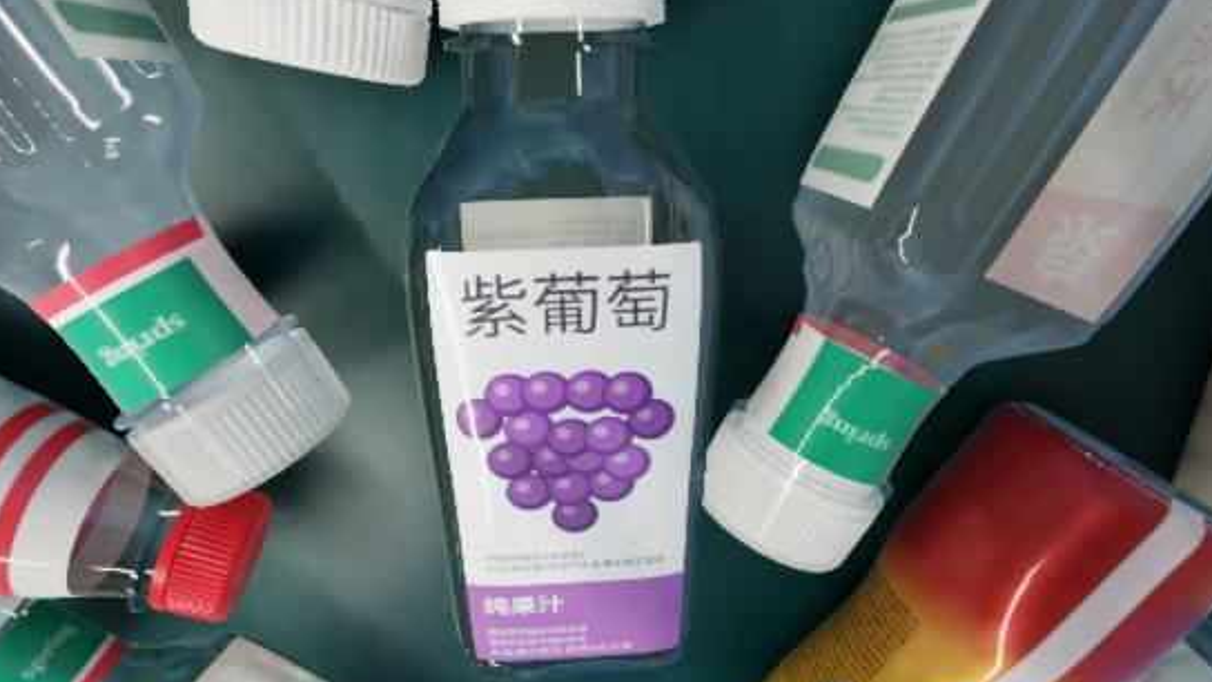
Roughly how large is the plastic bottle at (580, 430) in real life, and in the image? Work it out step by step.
Actual size ≈ 12.6 cm
Edge pixels: (535, 18), (607, 670)
Size in the image = √((607 - 535)² + (670 - 18)²) = 656 px
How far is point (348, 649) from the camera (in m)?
0.22
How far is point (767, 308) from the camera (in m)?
0.18
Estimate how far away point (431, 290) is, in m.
0.11
